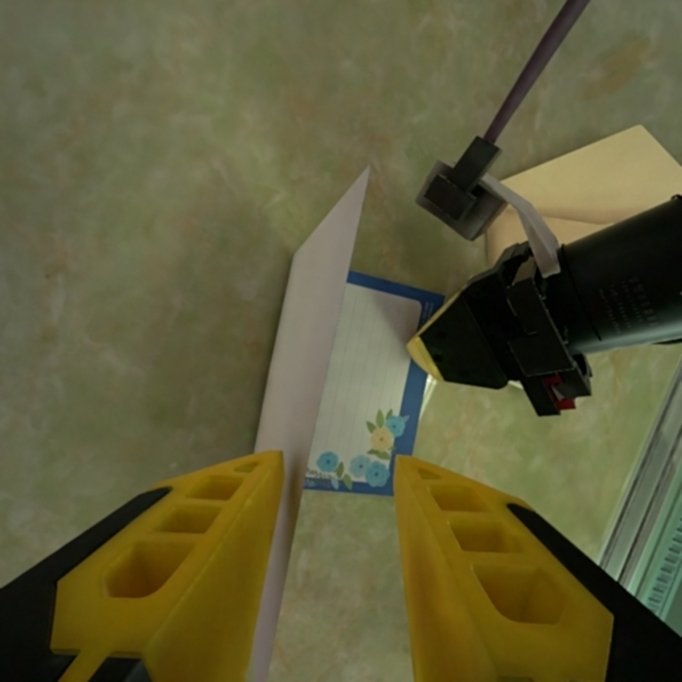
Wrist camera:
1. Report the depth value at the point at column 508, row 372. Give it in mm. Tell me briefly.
Depth: 154 mm.
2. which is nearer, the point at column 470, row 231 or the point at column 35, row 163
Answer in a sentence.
The point at column 470, row 231 is closer.
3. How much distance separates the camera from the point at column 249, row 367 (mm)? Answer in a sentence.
The camera is 192 mm from the point at column 249, row 367.
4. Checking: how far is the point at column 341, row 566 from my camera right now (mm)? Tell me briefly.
211 mm from the camera.
